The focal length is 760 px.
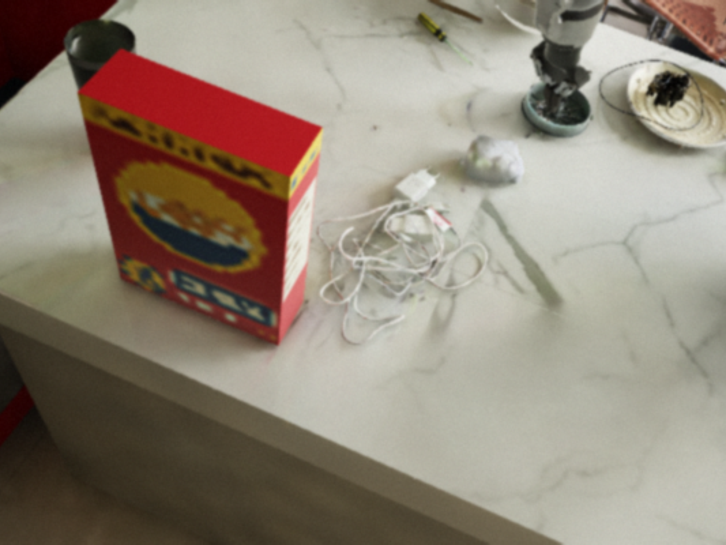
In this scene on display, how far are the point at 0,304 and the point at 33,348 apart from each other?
10.47 inches

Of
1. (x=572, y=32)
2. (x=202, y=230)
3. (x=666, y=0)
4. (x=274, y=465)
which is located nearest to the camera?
(x=202, y=230)

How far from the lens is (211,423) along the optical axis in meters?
1.138

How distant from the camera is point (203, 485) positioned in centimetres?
138.4

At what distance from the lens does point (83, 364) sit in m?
1.161

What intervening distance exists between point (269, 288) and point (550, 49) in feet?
1.710

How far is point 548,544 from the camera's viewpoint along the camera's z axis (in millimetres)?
845

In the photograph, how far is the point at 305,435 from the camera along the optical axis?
2.891ft

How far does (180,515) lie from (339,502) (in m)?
0.566

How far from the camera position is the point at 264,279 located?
2.702 feet

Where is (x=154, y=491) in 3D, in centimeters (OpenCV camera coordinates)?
(-41.7, 43.7, 153.6)

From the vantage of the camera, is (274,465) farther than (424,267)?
Yes

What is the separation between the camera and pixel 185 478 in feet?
4.575

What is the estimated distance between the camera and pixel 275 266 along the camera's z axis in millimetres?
795

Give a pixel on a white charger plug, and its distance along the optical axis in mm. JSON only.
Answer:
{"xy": [410, 184], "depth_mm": 1080}

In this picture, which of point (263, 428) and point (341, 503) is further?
point (341, 503)

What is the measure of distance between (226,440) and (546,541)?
52.8 centimetres

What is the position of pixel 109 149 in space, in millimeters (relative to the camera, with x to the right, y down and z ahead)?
(-247, -120, 752)

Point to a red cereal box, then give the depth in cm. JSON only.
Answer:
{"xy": [213, 154], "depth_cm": 69.6}
